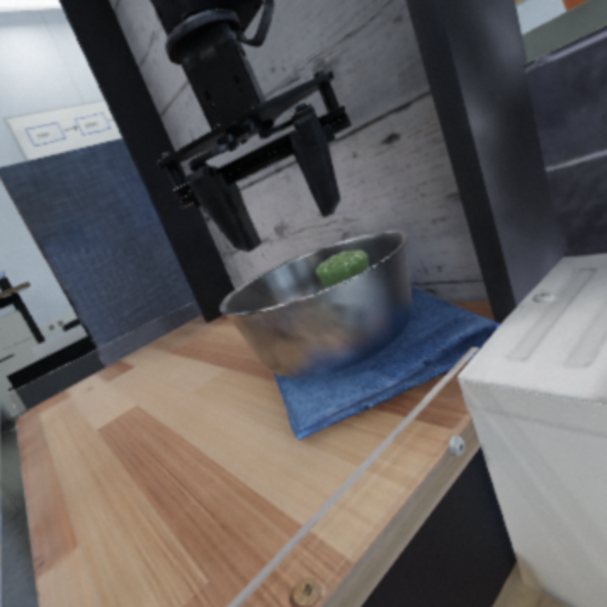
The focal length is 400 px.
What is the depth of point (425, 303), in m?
0.231
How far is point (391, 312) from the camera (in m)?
0.196
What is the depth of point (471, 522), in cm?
15.1
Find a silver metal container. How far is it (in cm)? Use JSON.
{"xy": [337, 327], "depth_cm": 18.7}
